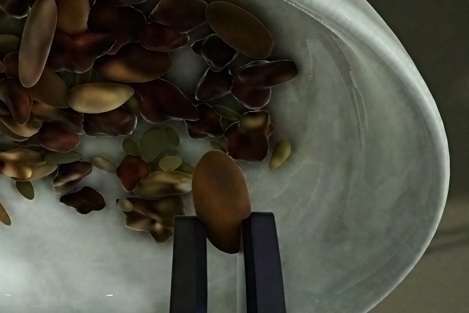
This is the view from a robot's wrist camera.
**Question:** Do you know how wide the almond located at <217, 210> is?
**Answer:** 1.1 cm

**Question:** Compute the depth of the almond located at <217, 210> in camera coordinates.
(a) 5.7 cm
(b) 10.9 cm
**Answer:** b

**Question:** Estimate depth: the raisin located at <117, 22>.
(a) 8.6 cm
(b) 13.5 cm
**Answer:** b

